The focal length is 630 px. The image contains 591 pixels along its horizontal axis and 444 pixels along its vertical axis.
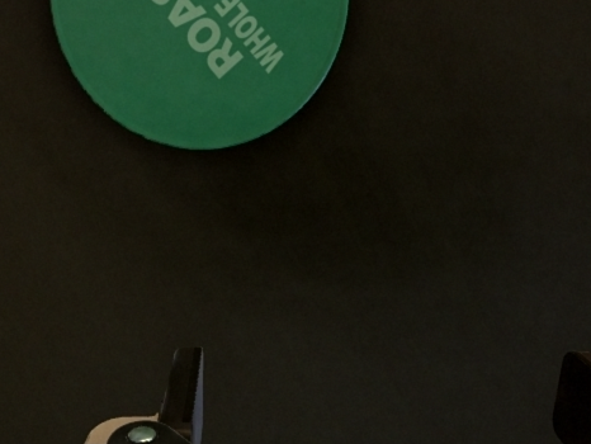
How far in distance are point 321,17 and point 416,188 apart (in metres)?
0.062

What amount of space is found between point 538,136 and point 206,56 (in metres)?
0.108

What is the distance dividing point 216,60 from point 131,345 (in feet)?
0.334

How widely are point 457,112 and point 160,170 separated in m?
0.097

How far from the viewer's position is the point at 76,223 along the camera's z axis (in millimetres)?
208

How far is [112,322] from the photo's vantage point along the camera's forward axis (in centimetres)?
21.6

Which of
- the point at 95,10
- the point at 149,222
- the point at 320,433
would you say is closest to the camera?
the point at 95,10

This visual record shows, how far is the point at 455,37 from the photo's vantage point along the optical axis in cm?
20.2

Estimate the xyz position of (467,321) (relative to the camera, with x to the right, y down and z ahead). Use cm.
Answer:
(5.9, 3.5, 22.3)

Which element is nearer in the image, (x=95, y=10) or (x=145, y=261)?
(x=95, y=10)

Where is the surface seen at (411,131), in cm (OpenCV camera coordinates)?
(3.7, -2.9, 20.8)

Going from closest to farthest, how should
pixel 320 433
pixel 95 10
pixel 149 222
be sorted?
pixel 95 10, pixel 149 222, pixel 320 433

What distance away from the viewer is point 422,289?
22.0 centimetres

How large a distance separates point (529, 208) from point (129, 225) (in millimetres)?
132

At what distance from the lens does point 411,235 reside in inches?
8.47

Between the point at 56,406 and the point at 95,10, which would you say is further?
the point at 56,406

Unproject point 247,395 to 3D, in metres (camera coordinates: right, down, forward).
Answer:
(-0.017, 0.062, 0.225)

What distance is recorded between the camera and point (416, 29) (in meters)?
0.201

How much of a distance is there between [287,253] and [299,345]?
0.034 m

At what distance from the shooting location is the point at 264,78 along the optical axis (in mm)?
195

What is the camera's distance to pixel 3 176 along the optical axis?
20.3 cm

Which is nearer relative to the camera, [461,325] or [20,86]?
[20,86]

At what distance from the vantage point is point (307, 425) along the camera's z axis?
22.9 centimetres
